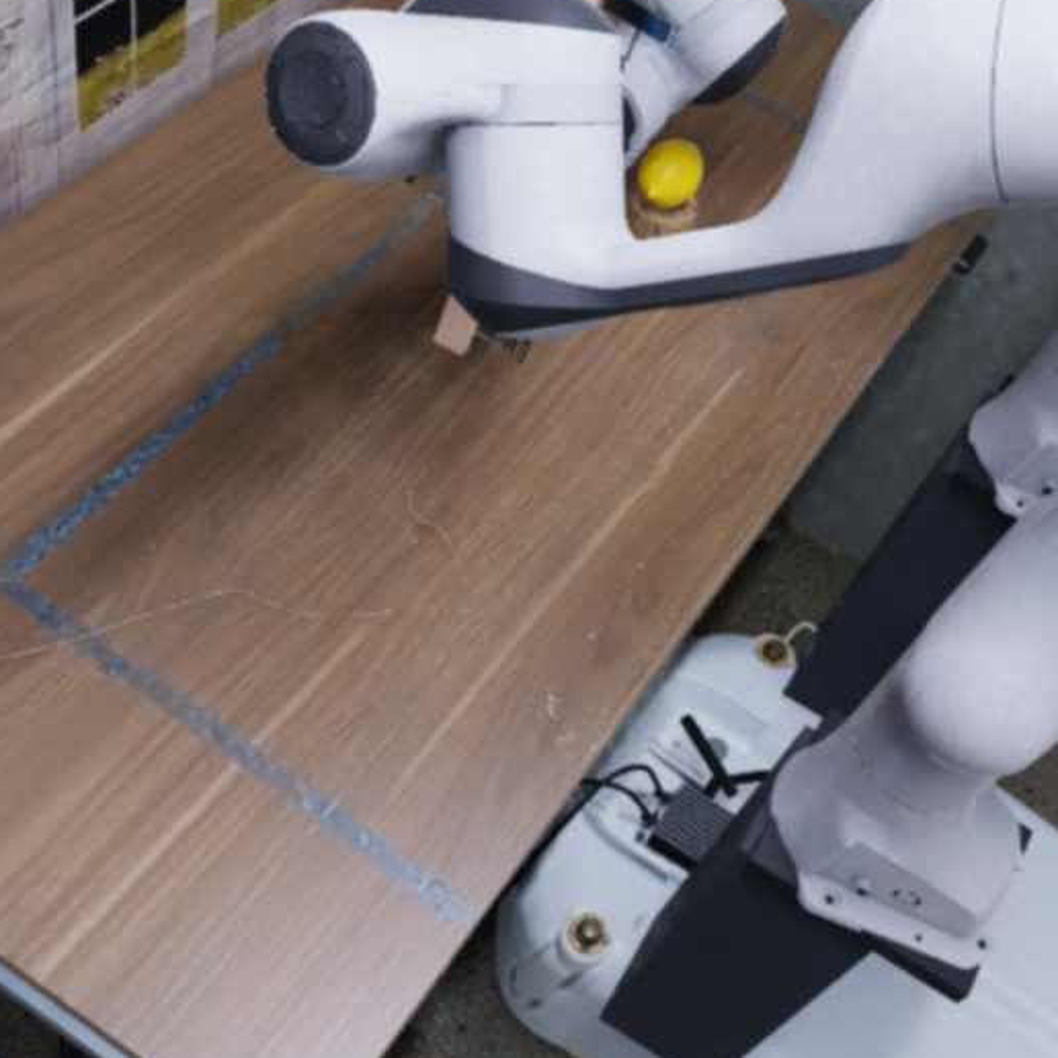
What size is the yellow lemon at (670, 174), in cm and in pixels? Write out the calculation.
Physical size ≈ 6.3 cm
Opposite edges: (670, 139), (670, 206)
Size in pixels = 206 - 139 = 67 px
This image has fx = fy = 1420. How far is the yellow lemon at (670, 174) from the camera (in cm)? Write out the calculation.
Distance = focal length · physical size / size in pixels = 1420 · 6.3 / 67 = 133.5 cm
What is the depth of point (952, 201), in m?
0.654
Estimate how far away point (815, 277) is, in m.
0.691
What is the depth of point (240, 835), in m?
1.063
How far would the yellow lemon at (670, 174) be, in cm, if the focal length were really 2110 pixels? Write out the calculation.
Distance = focal length · physical size / size in pixels = 2110 · 6.3 / 67 = 198.4 cm
